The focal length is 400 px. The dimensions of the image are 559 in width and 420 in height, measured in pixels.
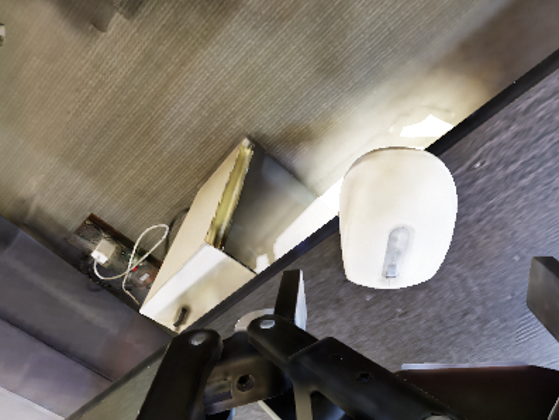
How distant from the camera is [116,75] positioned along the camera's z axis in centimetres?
95.3

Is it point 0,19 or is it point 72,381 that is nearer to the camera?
point 0,19

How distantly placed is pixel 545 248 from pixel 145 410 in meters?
0.247

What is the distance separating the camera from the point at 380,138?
0.964m

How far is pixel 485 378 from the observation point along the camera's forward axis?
0.083 m

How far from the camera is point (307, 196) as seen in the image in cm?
99.2

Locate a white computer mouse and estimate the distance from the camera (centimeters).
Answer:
(393, 190), 19.1 centimeters

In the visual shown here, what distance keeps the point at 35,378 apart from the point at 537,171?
1104 millimetres

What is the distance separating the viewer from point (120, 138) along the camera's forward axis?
1032 millimetres

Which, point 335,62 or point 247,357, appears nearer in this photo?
point 247,357

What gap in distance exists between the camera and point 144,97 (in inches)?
38.30

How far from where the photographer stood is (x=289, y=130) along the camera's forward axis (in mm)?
977

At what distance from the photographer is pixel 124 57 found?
93.0 centimetres

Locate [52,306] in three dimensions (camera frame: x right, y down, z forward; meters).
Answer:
(-0.589, 0.261, 1.095)

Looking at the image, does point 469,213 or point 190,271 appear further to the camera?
point 190,271

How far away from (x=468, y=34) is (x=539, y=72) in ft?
2.465

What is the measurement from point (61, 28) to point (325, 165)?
2.079 ft

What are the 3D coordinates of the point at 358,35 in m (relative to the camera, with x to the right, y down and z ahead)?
(0.171, -0.356, 0.856)
